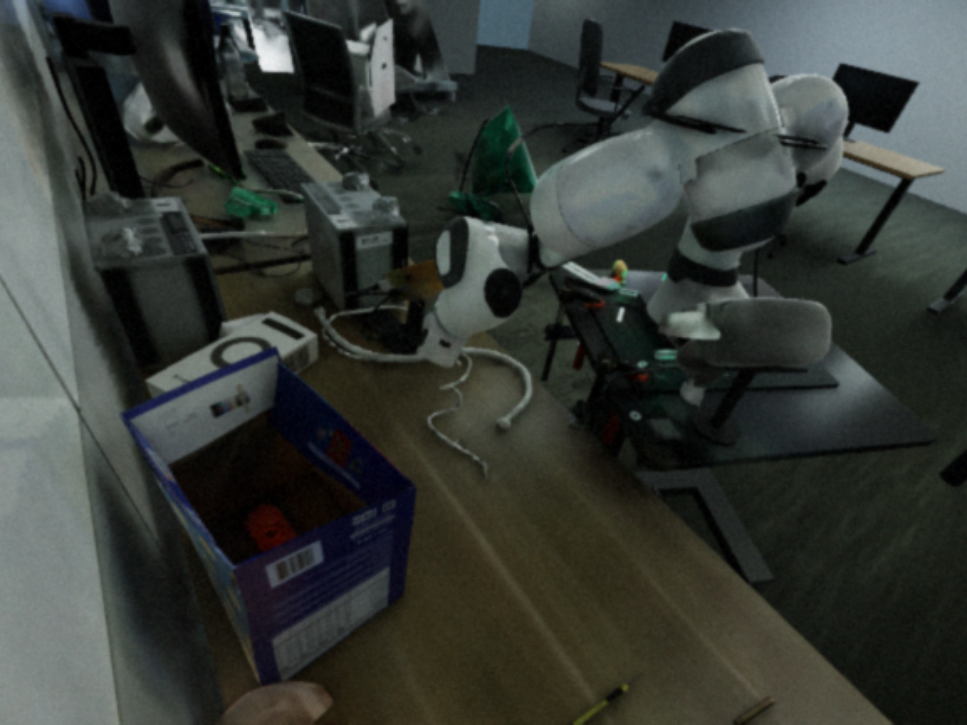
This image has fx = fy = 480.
Judging from the image, the open cardboard box at (279,616) is about 33.4 centimeters long.
The direct distance between the computer monitor at (141,27) and the open cardboard box at (279,616) works out to 115.9 centimeters.
Of the open cardboard box at (279,616) and the computer monitor at (141,27), the shallower in depth is the open cardboard box.
